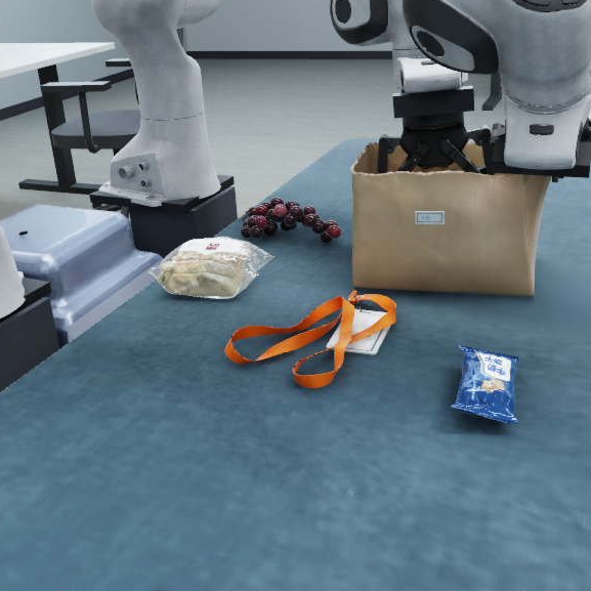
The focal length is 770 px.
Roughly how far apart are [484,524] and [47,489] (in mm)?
363

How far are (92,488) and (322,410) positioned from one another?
0.224 m

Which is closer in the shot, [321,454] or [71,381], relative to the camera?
[321,454]

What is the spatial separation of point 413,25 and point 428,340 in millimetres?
341

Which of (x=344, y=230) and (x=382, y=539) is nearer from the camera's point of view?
(x=382, y=539)

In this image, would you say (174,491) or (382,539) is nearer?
(382,539)

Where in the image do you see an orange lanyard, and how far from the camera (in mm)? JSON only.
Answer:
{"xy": [384, 300], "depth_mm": 924}

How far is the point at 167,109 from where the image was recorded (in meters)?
1.272

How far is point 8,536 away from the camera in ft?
2.005

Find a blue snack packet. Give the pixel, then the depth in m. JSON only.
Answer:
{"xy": [493, 376], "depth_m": 0.728}

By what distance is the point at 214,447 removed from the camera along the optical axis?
0.703 m

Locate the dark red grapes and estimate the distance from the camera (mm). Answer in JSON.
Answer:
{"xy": [261, 215], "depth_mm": 1162}

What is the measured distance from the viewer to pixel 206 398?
2.545ft

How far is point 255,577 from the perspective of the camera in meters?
0.561

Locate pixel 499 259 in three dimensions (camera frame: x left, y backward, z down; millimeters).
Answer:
(-244, -927, -43)

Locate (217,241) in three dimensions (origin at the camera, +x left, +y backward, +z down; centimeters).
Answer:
(10.3, -101.0, -7.1)

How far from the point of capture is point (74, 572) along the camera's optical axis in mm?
574

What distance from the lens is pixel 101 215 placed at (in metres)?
1.215

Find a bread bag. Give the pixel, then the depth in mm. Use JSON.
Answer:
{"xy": [187, 264], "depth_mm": 969}

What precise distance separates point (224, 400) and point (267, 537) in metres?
0.198

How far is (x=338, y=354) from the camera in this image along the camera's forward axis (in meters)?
0.813
